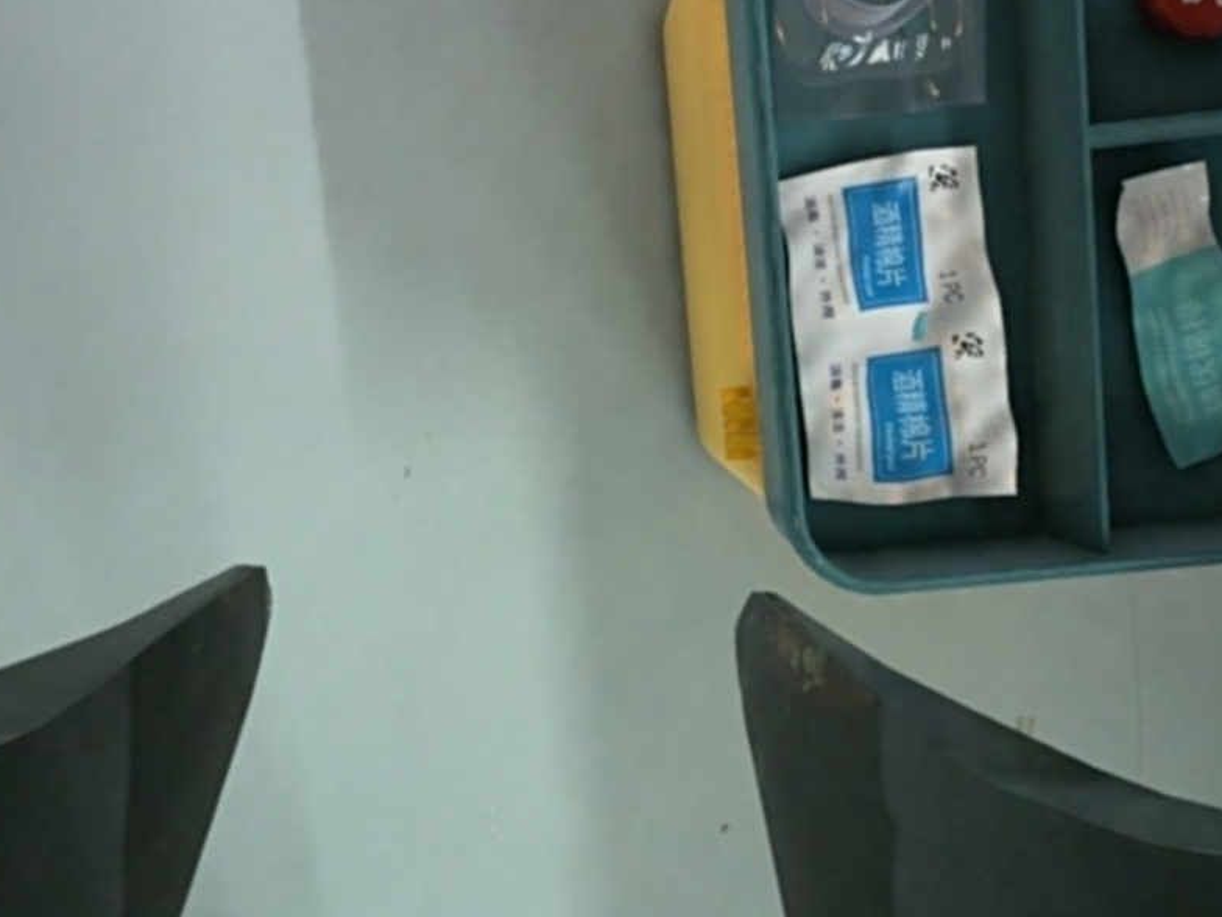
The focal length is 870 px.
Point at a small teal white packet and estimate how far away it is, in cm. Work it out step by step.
Pixel: (1204, 396)
Opposite edges: (1165, 170), (1215, 455)
Size in pixels = √((1215 − 1165)² + (455 − 170)²) = 289 px
Real size ≈ 7.5 cm
Distance from the camera = focal length × real size ÷ size in pixels = 870 × 7.5 ÷ 289 = 22.6 cm
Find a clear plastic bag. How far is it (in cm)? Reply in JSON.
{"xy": [853, 21], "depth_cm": 21.3}
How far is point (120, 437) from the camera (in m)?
0.404
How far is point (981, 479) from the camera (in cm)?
21.8
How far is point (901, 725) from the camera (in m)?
0.090
